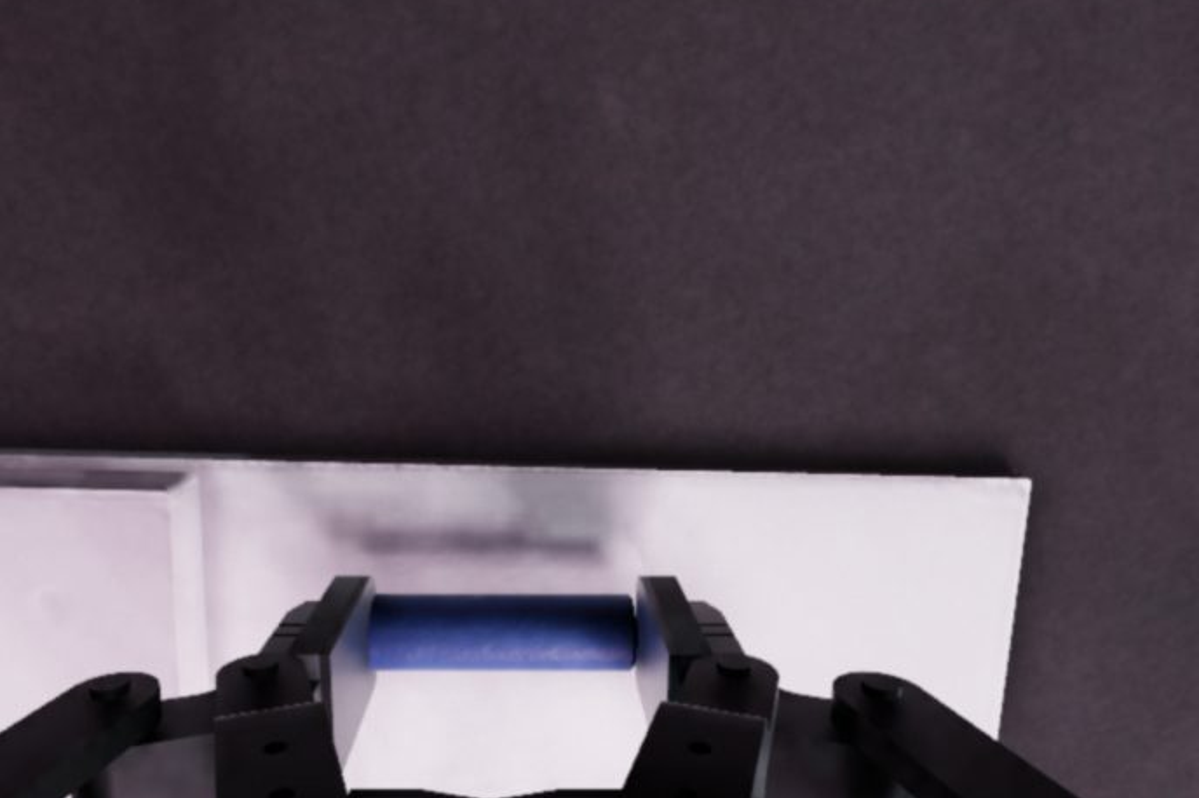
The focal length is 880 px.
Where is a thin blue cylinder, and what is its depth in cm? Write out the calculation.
Location: (396, 638)
Edges: (368, 632), (637, 632)
Apparent size = 637 - 368 = 269 px
Real size ≈ 4.9 cm
Depth = focal length * real size / apparent size = 880 * 4.9 / 269 = 16.0 cm
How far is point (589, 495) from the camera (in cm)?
17.8
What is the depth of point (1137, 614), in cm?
18.9
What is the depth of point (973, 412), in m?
0.18
